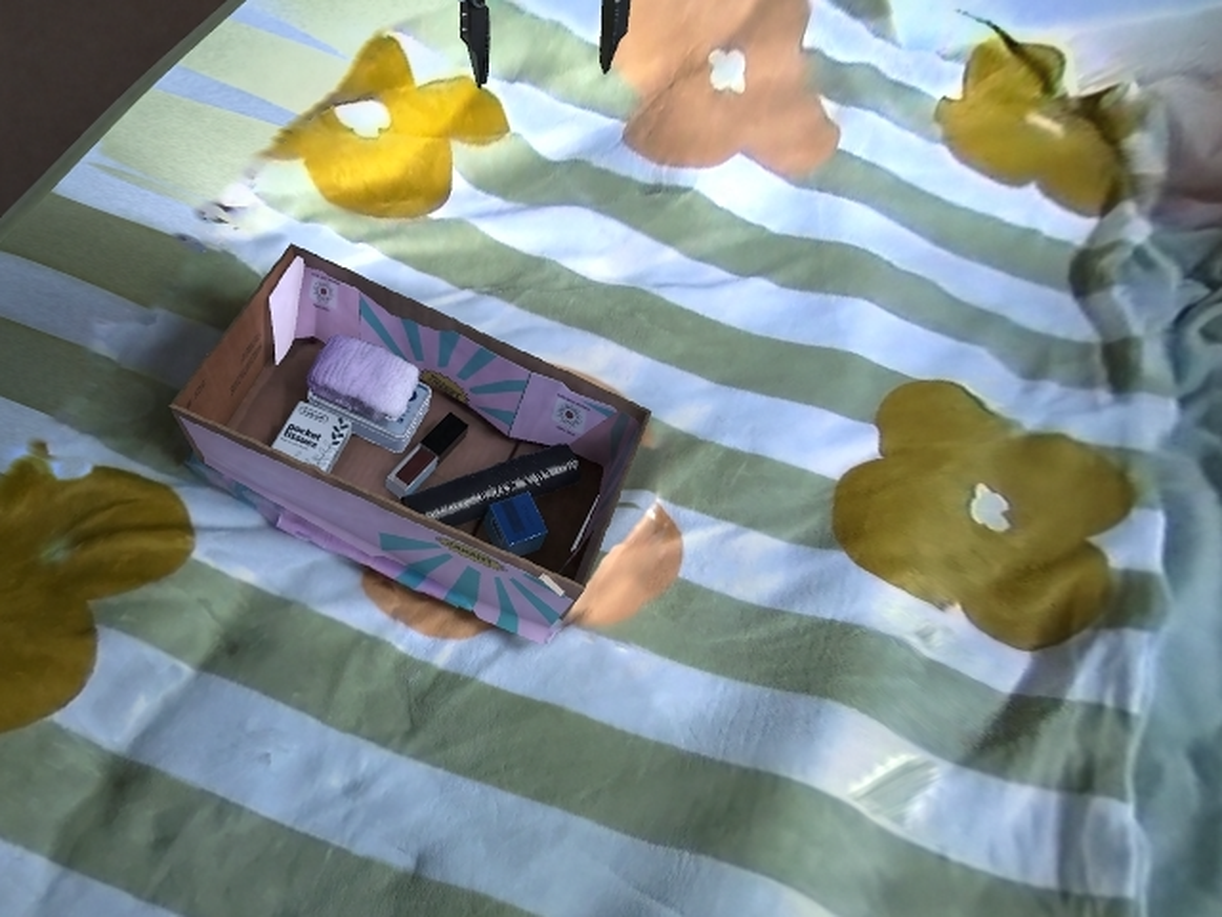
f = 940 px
Say the depth of the small blue carton. Report lengths in centimeters.
Approximately 74 cm.

how long is the thing, the fuzzy lavender cloth
Report lengths in centimeters.
Approximately 8 cm.

how wide would u say the fuzzy lavender cloth is
Report lengths in centimeters.
Approximately 6 cm.

What is the depth value of the fuzzy lavender cloth in centimeters?
Approximately 75 cm.

The lip gloss at pixel (400, 476) is how far from the small blue carton at pixel (529, 530) in centimeters?
Approximately 11 cm.

